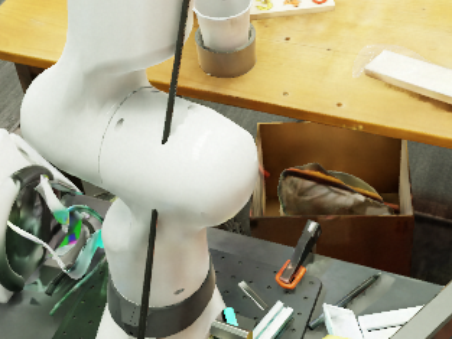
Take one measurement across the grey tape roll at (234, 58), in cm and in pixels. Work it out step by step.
Actual size ~ 8.6 cm
Edge pixels: (197, 54), (255, 49)
Apparent size = sqrt((255 - 197)**2 + (54 - 49)**2) = 58 px
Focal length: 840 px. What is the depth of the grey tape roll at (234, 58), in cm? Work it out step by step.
Distance from the camera = focal length * actual size / apparent size = 840 * 8.6 / 58 = 124.6 cm
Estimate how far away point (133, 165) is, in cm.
75.0
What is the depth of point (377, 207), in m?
1.834
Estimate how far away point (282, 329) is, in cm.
103.7
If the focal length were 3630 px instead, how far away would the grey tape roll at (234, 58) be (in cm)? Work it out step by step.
Distance from the camera = focal length * actual size / apparent size = 3630 * 8.6 / 58 = 538.2 cm
